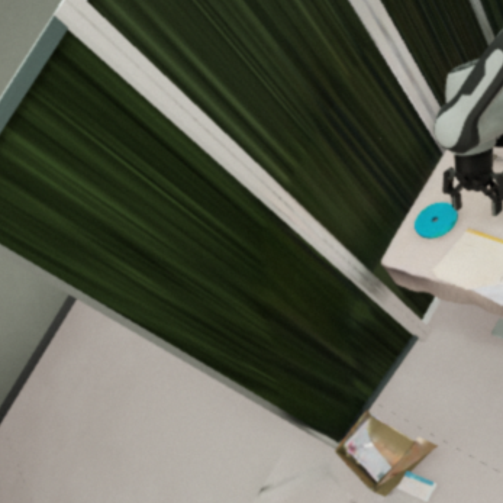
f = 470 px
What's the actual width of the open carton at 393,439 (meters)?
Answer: 0.27 meters
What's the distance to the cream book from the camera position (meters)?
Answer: 1.22 meters
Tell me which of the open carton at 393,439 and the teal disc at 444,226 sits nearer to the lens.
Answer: the teal disc
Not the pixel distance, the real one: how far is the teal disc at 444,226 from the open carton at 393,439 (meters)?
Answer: 0.96 meters
